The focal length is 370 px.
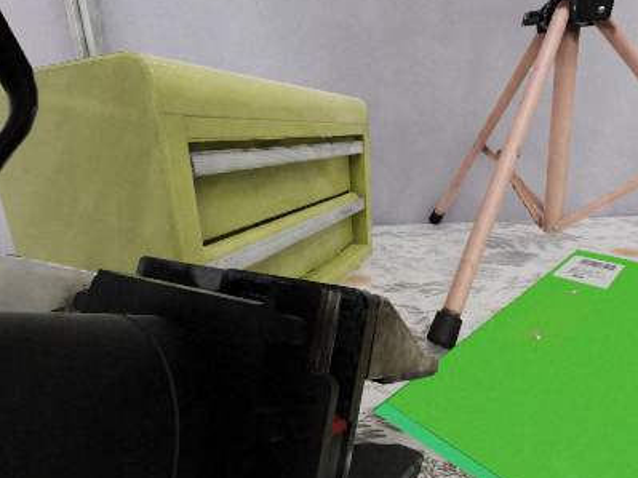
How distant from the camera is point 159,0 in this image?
547 millimetres

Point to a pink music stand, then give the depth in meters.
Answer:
[568, 15], 0.289 meters

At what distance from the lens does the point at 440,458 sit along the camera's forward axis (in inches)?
6.40

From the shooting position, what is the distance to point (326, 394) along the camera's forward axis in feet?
0.259

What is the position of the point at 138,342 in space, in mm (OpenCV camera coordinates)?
(-37, 22, 83)

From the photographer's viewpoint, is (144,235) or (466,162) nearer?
(144,235)

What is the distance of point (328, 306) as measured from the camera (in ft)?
0.287

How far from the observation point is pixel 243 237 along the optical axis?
0.850 ft

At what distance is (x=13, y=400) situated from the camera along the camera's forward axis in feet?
0.197

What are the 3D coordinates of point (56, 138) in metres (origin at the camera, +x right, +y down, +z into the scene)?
(-0.144, -0.057, 0.224)

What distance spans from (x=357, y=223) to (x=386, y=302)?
342 millimetres

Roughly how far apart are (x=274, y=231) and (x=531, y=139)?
46.6 centimetres

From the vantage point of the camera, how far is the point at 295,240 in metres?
0.297

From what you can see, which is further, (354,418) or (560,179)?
(560,179)

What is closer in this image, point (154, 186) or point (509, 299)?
point (154, 186)

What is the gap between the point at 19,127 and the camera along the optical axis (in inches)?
2.71

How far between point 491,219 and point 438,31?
391 mm

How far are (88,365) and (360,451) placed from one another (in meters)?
0.114
